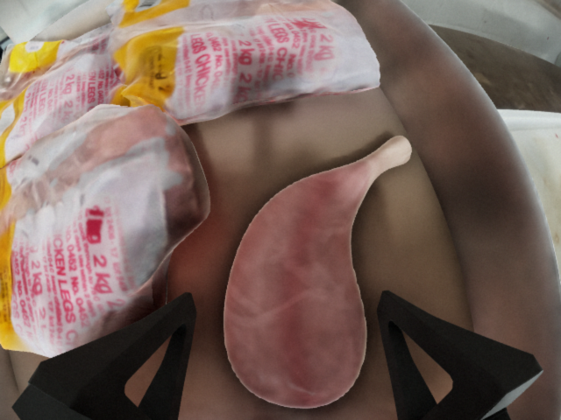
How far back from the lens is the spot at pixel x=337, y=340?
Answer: 10 cm
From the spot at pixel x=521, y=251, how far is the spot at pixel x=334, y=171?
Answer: 11 cm
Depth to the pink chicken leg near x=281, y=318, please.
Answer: 11 cm
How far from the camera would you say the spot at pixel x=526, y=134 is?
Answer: 16 cm
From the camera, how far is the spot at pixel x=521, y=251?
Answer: 8 cm
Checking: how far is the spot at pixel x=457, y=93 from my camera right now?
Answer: 10 cm
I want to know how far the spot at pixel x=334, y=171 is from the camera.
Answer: 14 cm
